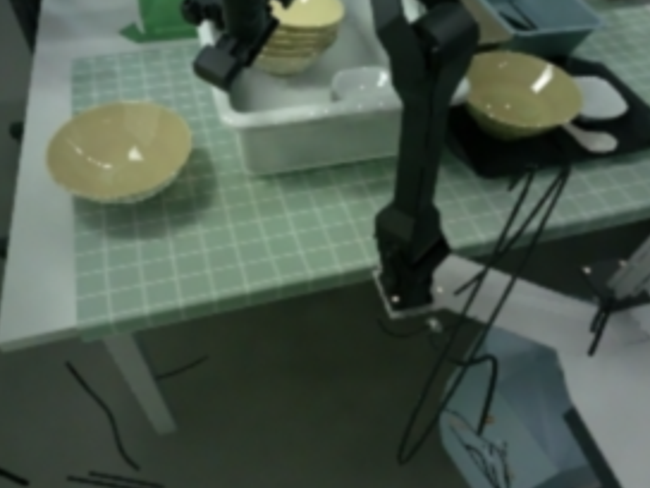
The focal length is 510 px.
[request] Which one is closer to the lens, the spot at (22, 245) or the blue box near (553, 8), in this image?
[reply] the spot at (22, 245)
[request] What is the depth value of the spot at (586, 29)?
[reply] 106.6 cm
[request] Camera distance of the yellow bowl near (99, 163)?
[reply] 83.3 cm
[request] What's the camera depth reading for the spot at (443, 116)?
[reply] 54.2 cm
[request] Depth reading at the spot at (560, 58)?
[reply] 113.6 cm
